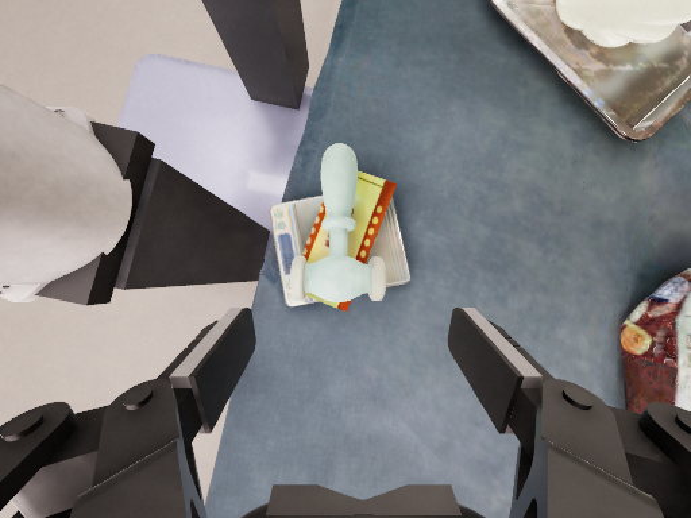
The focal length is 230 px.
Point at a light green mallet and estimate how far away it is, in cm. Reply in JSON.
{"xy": [335, 277], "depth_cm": 15.8}
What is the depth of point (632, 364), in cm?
22.3
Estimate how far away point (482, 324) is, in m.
0.081
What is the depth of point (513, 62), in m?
0.258
